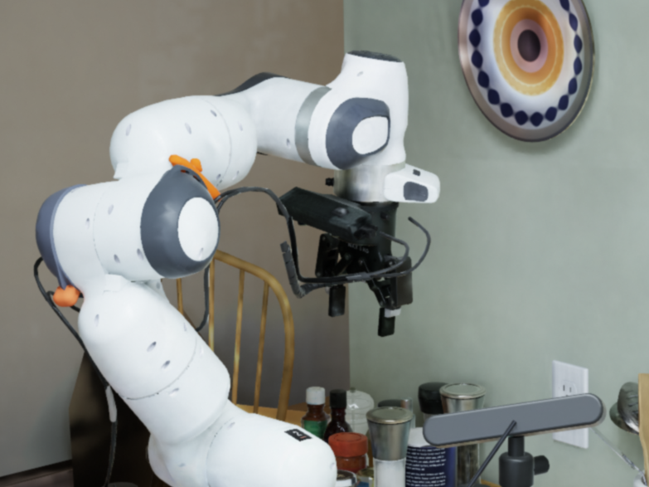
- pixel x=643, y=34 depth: 3.73 metres
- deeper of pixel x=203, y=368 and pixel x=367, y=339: pixel x=367, y=339
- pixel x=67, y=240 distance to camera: 3.12 metres
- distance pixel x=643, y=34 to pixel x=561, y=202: 0.29 metres
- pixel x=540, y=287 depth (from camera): 3.97 metres
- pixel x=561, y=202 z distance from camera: 3.90 metres
